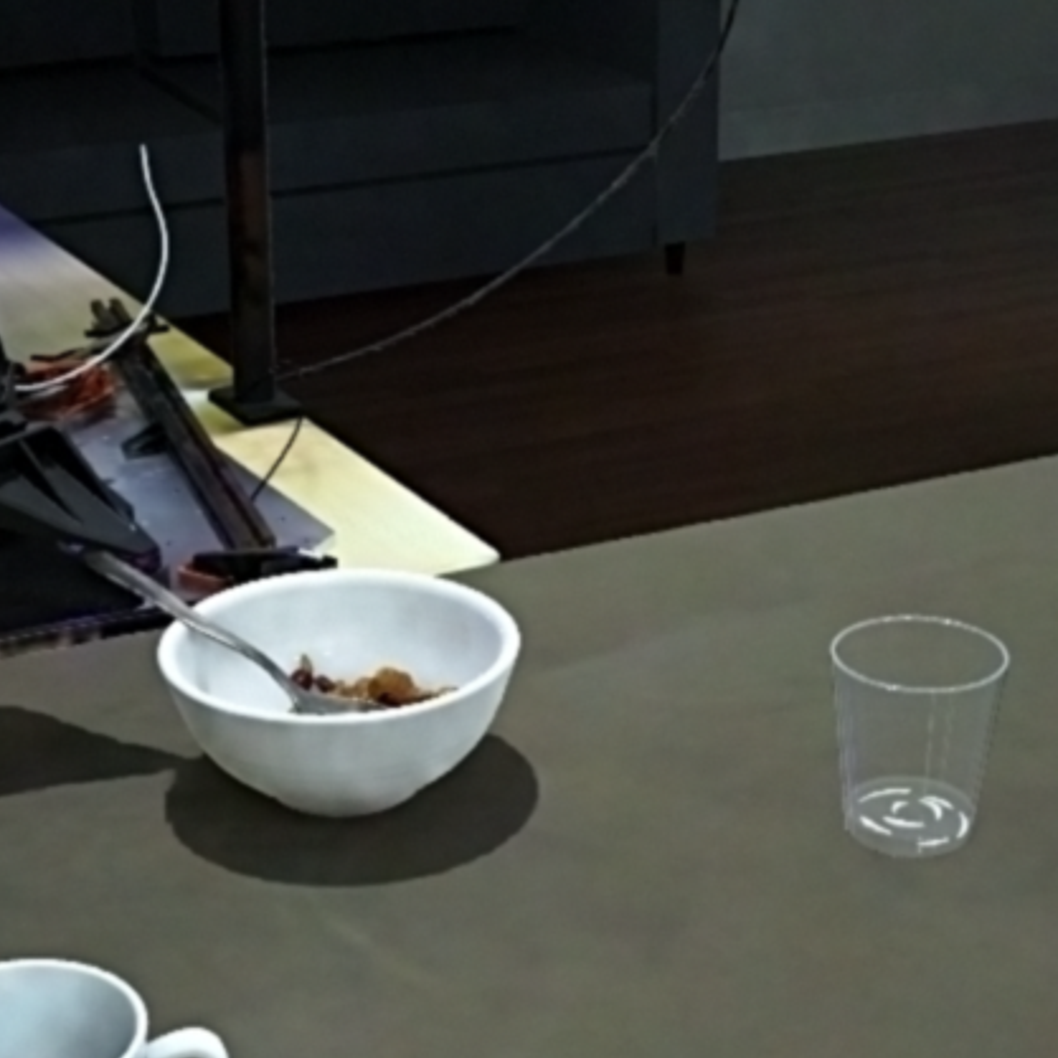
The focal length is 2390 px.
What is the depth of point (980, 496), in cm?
145.2
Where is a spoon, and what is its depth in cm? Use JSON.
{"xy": [320, 701], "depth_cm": 110.6}
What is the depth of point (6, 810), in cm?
109.6
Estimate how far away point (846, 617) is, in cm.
128.9
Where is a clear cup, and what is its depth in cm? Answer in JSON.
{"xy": [932, 754], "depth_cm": 102.2}
